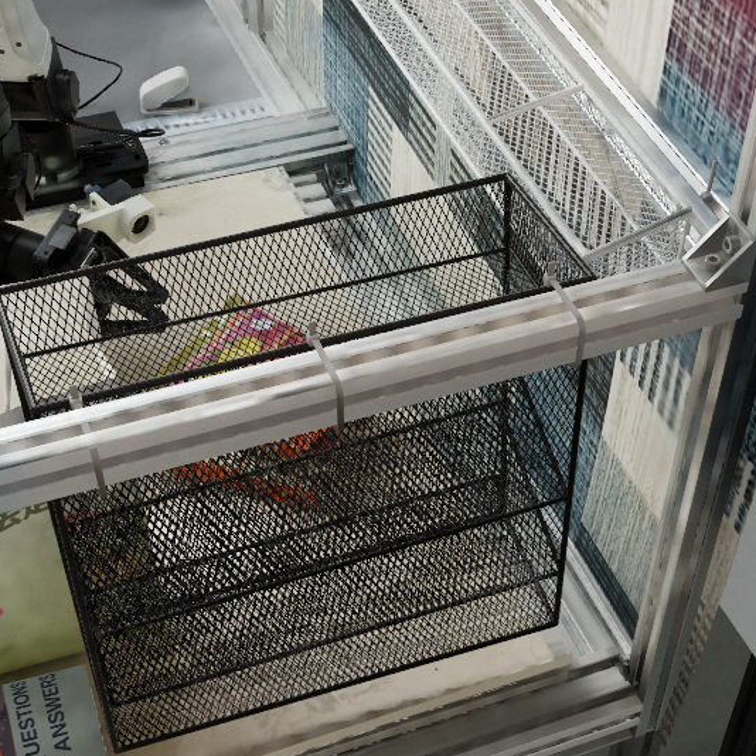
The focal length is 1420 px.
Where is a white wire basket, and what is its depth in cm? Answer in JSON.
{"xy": [514, 162], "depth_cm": 88.0}
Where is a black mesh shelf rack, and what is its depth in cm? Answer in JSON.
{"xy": [17, 363], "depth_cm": 75.3}
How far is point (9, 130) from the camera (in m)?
1.209
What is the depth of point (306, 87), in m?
1.638
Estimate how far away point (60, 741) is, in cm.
100.3
